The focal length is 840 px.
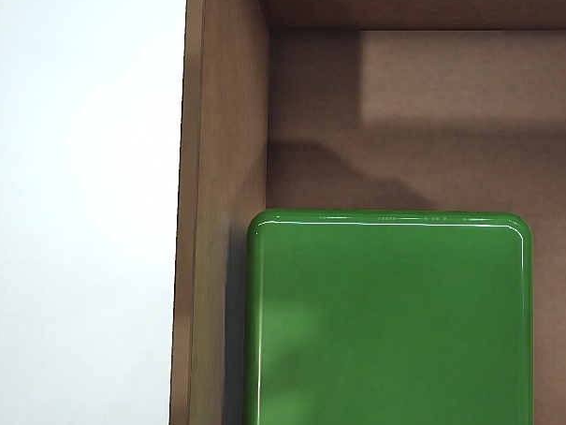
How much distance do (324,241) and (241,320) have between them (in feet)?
0.079

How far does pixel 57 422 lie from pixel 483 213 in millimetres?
194

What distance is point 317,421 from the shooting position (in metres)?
0.093

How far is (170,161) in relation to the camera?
25.7 centimetres

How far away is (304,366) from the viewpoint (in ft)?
0.307

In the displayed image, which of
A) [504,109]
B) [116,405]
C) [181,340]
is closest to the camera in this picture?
[181,340]

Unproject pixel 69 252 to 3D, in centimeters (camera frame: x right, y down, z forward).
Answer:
(-6.6, 1.2, 25.8)

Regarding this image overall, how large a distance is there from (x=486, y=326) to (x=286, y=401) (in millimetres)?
24

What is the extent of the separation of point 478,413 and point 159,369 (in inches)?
6.81

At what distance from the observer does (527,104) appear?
0.140 m

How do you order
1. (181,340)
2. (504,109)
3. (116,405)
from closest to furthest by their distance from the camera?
(181,340) < (504,109) < (116,405)

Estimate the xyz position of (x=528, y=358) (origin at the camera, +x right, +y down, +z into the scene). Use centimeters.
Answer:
(2.7, 1.6, 9.3)

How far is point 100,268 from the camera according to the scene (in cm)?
25.6

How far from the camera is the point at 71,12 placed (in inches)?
10.37

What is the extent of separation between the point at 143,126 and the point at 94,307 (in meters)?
0.058

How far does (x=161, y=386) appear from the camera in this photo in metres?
0.252

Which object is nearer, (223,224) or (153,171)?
(223,224)

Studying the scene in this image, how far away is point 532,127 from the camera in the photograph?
140 mm

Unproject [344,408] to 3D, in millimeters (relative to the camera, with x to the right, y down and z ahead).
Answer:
(7, 22, 93)

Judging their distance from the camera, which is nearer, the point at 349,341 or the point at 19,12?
the point at 349,341

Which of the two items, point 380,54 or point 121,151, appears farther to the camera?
point 121,151

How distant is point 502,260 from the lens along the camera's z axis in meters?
0.094

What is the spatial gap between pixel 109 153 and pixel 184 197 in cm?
18.5
